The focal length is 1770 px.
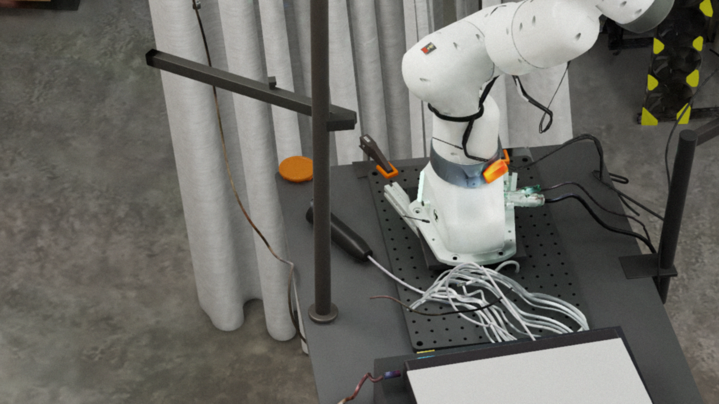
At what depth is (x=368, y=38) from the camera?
354.4 centimetres

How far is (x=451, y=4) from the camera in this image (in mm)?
5095

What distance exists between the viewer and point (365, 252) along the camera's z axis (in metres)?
3.027

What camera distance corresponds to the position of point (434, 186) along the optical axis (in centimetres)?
301.1

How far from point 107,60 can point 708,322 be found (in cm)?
180.5

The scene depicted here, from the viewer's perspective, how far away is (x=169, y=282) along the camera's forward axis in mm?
4217

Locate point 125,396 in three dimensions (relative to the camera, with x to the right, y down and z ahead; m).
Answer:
(-0.522, 0.434, 3.943)

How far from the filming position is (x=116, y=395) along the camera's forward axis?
394.4cm

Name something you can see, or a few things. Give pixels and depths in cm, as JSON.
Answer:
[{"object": "black cylinder", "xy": [357, 246], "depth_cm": 303.3}, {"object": "round orange lid", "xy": [290, 168], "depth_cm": 322.9}]

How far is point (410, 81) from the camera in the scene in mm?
2822

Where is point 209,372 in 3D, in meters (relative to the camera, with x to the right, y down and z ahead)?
(-0.339, 0.386, 4.002)

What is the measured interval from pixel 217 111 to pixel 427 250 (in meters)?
0.427

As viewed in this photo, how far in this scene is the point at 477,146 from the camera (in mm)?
2947

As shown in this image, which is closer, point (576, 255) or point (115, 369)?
point (576, 255)

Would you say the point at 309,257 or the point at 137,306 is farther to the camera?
the point at 137,306

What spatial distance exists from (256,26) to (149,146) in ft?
3.598

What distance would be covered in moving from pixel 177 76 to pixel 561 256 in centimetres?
100.7

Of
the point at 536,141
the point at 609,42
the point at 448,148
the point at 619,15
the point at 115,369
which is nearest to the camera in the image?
the point at 619,15
